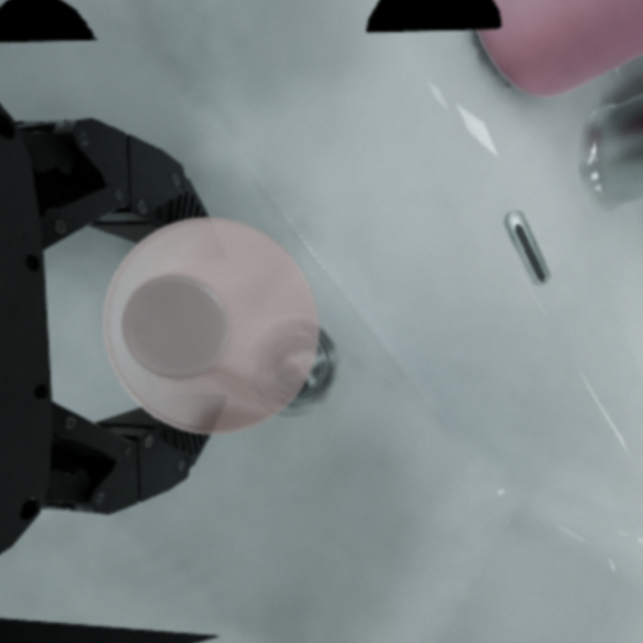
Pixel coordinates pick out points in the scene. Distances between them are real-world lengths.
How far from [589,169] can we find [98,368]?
0.865 feet

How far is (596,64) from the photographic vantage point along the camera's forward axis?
138 millimetres

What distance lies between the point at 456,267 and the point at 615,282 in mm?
86

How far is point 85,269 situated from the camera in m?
0.197

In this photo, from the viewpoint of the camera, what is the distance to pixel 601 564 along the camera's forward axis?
271 millimetres

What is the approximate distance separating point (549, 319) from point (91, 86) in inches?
10.42

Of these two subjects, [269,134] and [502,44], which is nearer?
[502,44]

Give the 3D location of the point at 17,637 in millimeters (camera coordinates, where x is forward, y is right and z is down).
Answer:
(13, -12, 12)

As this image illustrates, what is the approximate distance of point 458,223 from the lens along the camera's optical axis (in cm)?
18.9

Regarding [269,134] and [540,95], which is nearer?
[540,95]

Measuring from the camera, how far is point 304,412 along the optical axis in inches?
10.10

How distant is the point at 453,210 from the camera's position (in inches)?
7.34

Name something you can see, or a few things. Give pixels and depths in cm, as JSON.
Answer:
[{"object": "pink cup", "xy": [203, 358], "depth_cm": 22.0}]

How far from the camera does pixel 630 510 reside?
26.2 centimetres

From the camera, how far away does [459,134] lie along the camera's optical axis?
16.7 centimetres

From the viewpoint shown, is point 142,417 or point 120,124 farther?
point 120,124

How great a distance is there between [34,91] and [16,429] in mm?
193

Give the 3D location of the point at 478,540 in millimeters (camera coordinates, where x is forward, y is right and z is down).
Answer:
(313, 148, 210)
